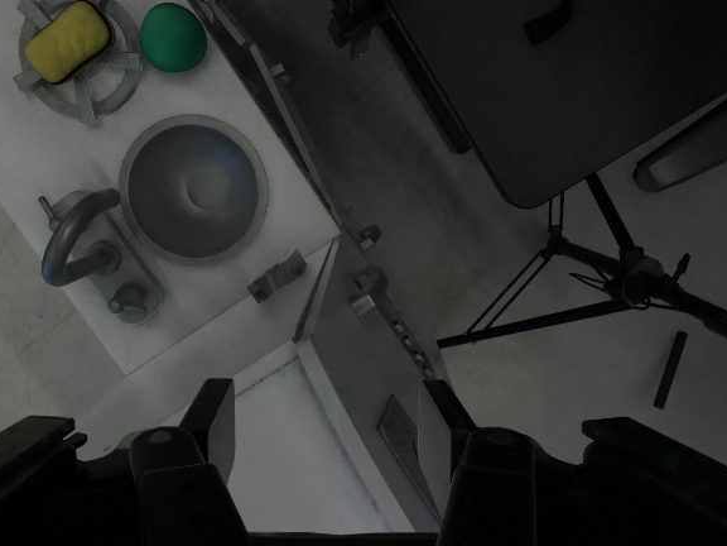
The distance from the camera to the grey sink bowl at (164, 185) is 73.4 centimeters.
The distance from the grey sink bowl at (164, 185) to the tap handle at (131, 295) is 14.3 centimeters.
In camera coordinates, the tap handle at (131, 295) has a depth of 66.9 centimeters.
In the comparison between the grey tap spout at (105, 197) and pixel (331, 295), the closer to the camera is pixel (331, 295).
The estimated distance from pixel (331, 295) to the grey tap spout at (105, 197) is 26.4 centimeters.
From pixel (8, 176) to pixel (539, 496) it is 72.6 centimeters.
The depth of pixel (56, 163) is 68.2 centimeters.
